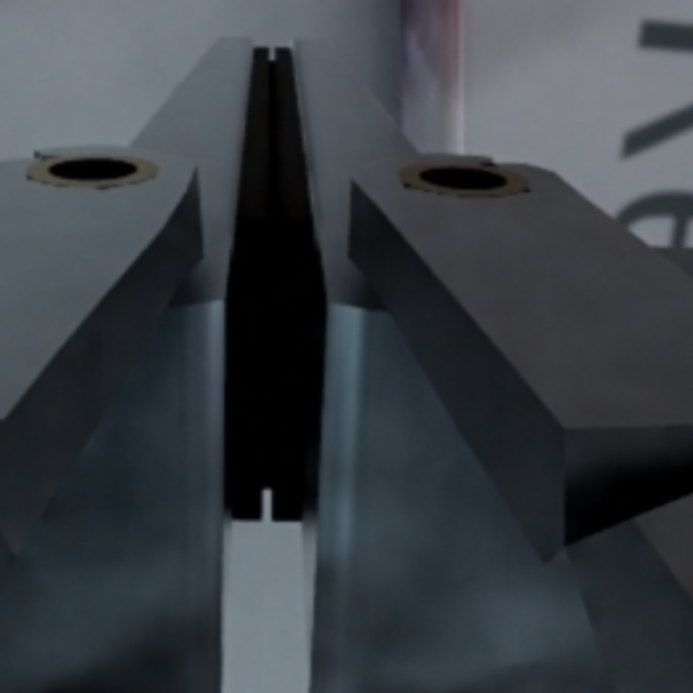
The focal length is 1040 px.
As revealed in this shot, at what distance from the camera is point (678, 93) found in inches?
6.14

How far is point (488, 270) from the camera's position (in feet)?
0.120

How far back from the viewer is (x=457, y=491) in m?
0.049

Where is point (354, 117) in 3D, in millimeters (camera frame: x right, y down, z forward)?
(1, -18, 83)

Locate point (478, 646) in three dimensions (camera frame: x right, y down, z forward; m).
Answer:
(0.006, 0.015, 0.052)

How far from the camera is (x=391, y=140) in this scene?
75 millimetres

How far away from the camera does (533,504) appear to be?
28 mm

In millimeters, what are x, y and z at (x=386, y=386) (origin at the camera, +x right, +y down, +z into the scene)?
(2, 2, 46)

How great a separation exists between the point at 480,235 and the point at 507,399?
0.038 ft

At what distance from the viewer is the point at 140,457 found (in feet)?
0.154

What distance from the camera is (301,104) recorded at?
0.088 metres

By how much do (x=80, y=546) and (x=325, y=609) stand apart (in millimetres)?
12

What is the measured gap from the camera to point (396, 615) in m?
0.051

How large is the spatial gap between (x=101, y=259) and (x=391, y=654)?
0.027m

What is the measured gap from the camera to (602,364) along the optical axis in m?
0.030

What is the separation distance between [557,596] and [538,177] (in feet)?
0.066
